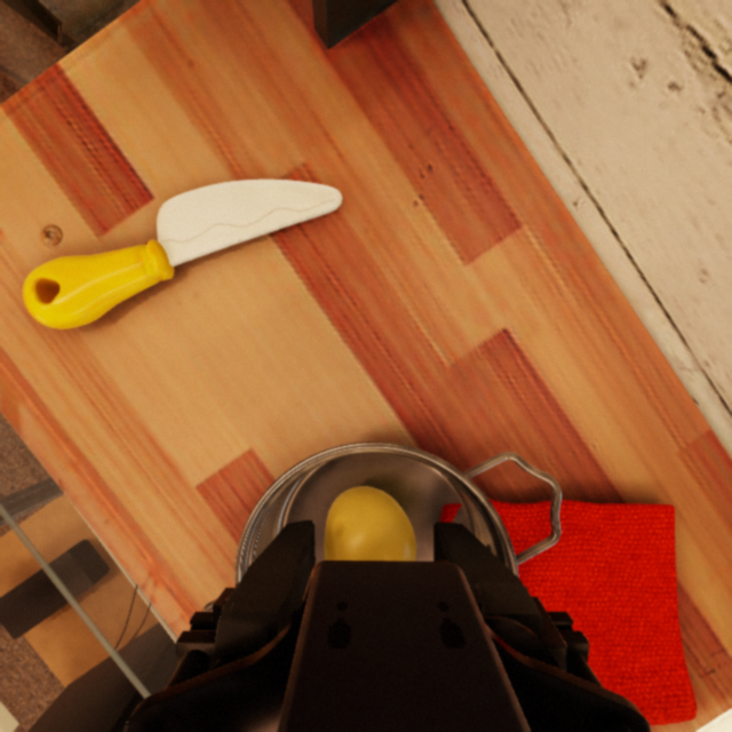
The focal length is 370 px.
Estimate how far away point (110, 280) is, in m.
0.140
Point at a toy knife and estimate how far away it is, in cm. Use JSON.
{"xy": [87, 277], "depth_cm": 13.9}
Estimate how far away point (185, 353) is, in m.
0.154
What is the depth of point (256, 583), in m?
0.096
